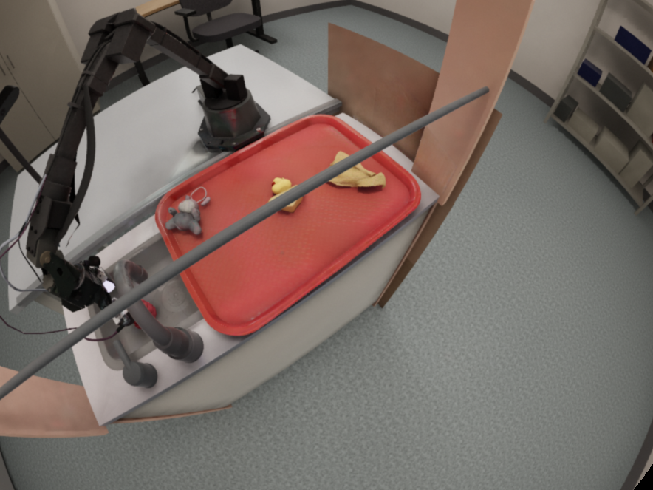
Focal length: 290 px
> Let me know how far beyond the tap knob at 130,370 the grey plush toy at 187,219 sits along the viewing direction. I need it in cm. Round it. Digits only.
12
> Let me know how far beyond the spot at pixel 138,15 the spot at pixel 396,66 sits along the viewing direction. I need it in cm. Round it. Digits only.
23
> Let me know how far beyond the spot at pixel 230,343 the spot at pixel 572,406 sits along the viewing direction. I need it in cm. Round it. Digits only.
52
> Let me know how far beyond the spot at pixel 128,15 the spot at pixel 476,386 sits along the viewing direction. I need it in cm. Round it. Digits only.
80
> Guess how far the spot at pixel 359,385 is from the lens. I need it in cm. Round it. Digits only.
100
> Judging from the image, how far is the spot at pixel 359,385 from the tap knob at 130,370, in cm? Round it. Digits only.
88
